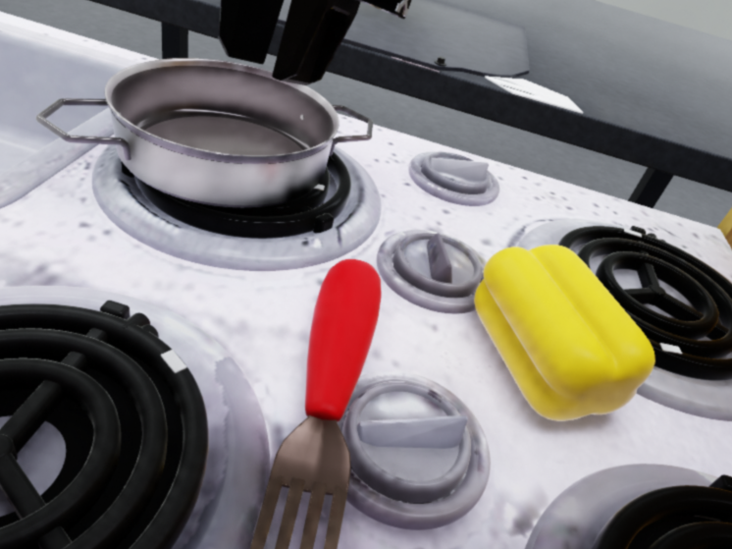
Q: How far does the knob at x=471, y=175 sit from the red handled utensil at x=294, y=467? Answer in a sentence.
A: The direct distance between the red handled utensil at x=294, y=467 and the knob at x=471, y=175 works out to 21.4 cm.
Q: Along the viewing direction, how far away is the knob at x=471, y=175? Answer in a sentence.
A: The knob at x=471, y=175 appears at a camera distance of 31.5 cm.
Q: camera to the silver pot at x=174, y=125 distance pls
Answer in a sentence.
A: The distance between the lens and the silver pot at x=174, y=125 is 27.4 cm.
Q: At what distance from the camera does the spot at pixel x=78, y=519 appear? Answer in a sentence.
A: The spot at pixel x=78, y=519 appears at a camera distance of 13.0 cm.
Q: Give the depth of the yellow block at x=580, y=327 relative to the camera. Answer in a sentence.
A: Along the camera's viewing axis, the yellow block at x=580, y=327 is 17.8 cm out.
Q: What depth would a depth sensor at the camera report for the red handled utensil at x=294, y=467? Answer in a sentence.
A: Measured from the camera, the red handled utensil at x=294, y=467 is 15.1 cm away.
